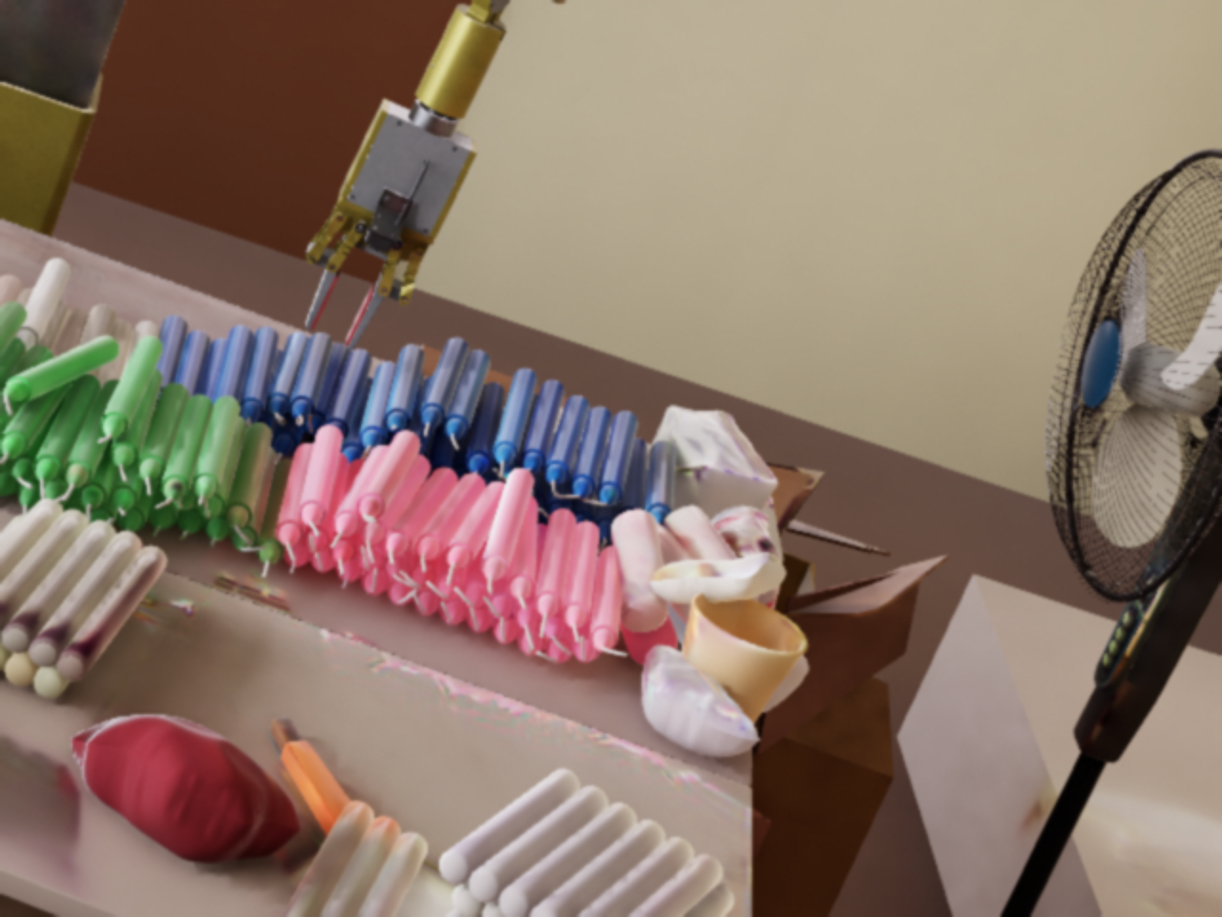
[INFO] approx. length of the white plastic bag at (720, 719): 0.1 m
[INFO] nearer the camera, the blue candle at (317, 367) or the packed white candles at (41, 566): the packed white candles
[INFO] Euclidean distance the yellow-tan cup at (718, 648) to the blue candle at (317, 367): 0.5 m
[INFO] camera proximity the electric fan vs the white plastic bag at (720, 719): the white plastic bag
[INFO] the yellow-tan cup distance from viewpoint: 3.1 m
